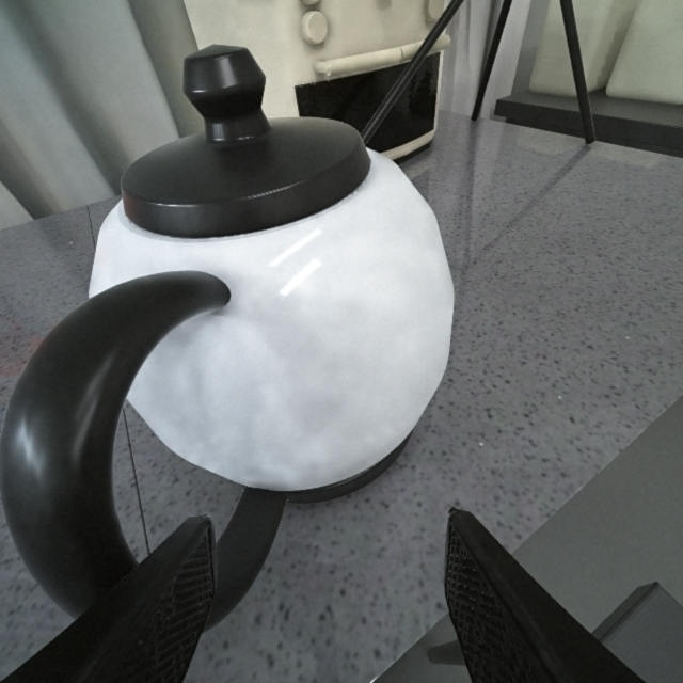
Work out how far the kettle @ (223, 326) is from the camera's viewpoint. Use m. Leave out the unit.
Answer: 0.097
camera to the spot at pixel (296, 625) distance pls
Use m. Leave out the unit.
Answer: 0.156
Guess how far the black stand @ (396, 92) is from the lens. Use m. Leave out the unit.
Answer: 0.402
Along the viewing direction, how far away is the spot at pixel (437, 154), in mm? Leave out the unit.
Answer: 554
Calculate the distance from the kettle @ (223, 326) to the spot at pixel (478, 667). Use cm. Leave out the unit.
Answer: 9.6
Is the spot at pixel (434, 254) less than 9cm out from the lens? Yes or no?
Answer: No
